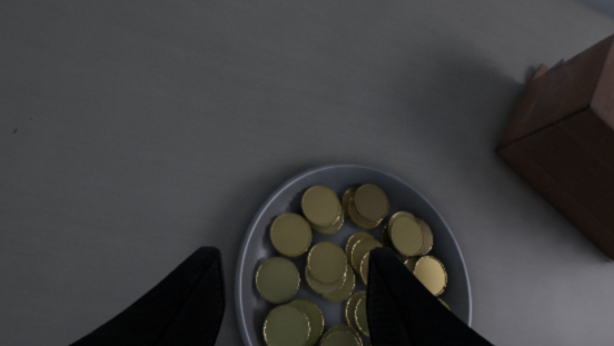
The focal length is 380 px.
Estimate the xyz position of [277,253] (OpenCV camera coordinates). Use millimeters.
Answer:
(-22, 62, 287)

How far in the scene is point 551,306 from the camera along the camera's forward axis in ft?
1.190

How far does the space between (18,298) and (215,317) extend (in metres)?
0.193

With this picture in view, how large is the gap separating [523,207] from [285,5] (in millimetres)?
325

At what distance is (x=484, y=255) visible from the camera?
35.6 cm

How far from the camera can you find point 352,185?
329mm

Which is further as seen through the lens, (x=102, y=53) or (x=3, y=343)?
(x=102, y=53)

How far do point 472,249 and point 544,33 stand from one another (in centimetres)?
36.3

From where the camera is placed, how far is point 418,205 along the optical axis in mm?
335

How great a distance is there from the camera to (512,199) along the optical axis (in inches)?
15.53

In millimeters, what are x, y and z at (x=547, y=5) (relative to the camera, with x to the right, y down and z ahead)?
(356, -248, 555)

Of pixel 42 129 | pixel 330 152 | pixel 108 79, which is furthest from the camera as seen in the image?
pixel 330 152

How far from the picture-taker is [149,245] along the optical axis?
26.1cm

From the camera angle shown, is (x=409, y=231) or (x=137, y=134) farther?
(x=409, y=231)

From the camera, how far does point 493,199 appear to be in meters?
0.385

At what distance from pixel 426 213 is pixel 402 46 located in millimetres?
195

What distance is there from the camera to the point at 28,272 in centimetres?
23.2
